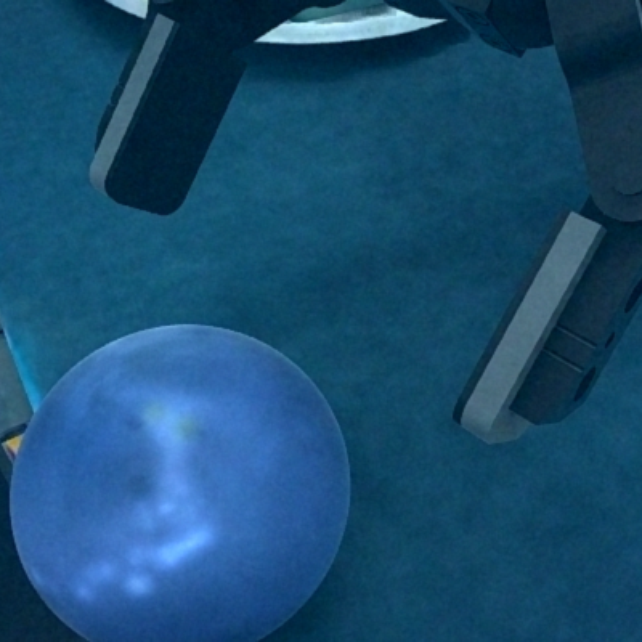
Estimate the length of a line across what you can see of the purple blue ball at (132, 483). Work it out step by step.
Real span ≈ 5.7 cm
Endpoints: (11, 483), (349, 483)
Apparent span = 349 − 11 = 338 px
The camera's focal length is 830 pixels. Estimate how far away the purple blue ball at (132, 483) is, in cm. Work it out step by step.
Distance = focal length × real span / apparent span = 830 × 5.7 / 338 = 14.0 cm
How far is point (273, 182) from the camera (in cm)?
26.9
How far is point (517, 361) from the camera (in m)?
0.12
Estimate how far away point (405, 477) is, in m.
0.20
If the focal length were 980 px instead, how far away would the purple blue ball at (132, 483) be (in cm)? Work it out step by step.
Distance = focal length × real span / apparent span = 980 × 5.7 / 338 = 16.5 cm
